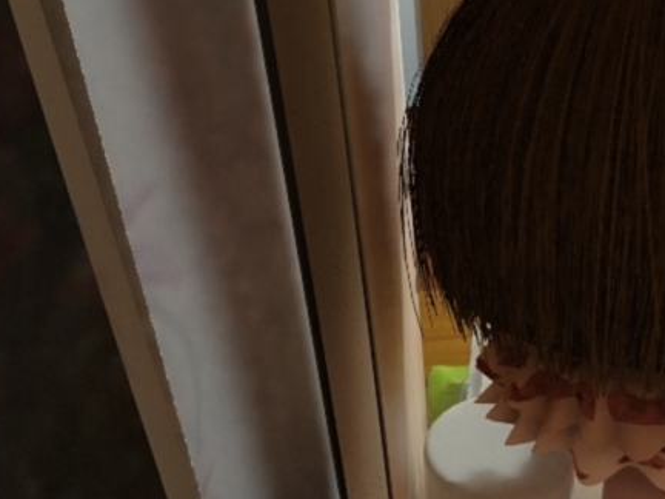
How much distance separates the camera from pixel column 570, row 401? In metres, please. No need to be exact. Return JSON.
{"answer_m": 0.24}

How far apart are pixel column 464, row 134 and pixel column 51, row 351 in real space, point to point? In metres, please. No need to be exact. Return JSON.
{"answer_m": 0.44}

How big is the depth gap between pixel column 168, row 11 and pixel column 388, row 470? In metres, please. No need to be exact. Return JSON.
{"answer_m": 0.20}

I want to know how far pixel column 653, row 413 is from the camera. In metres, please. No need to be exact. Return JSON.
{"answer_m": 0.22}

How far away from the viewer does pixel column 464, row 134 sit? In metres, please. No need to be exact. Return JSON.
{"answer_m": 0.21}

